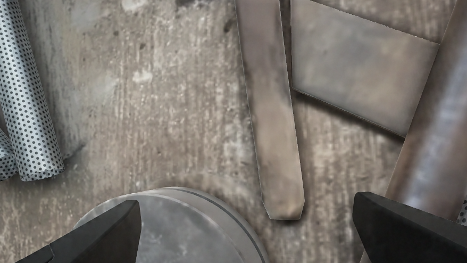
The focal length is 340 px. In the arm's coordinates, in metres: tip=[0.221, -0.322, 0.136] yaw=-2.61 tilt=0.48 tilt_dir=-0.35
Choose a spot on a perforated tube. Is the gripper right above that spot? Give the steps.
Perforated tube: pixel (7, 33)
Where the gripper would land: (292, 178)
Error right in the image ≈ -0.271 m
Error up in the image ≈ 0.151 m
Image right, in the arm's axes = (cos(yaw), sin(yaw)) = (cos(-2.61), sin(-2.61)) = (-0.862, -0.507)
Image up, in the arm's axes = (-sin(yaw), cos(yaw)) = (0.507, -0.862)
Move = error right × image right + error up × image up = -0.271 × (-0.862, -0.507) + 0.151 × (0.507, -0.862) = (0.310, 0.007) m
Target = tip + move = (0.221, -0.322) + (0.310, 0.007) = (0.531, -0.315) m
Length of the move = √(0.310² + 0.007²) = 0.310 m
Lined up (within 0.02 m)? 0.310 ≥ 0.02, so no
